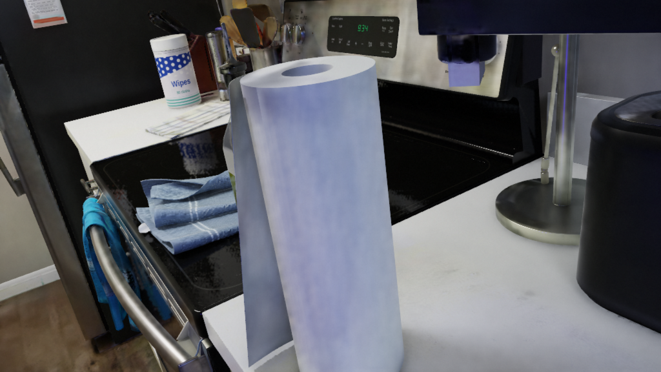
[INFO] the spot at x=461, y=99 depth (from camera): 94.4 cm.
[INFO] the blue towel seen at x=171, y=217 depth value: 80.2 cm.
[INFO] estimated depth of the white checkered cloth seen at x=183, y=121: 140.3 cm.
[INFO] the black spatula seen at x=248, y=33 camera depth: 137.7 cm.
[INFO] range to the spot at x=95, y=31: 167.9 cm.
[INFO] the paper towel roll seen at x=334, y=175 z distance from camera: 36.9 cm.
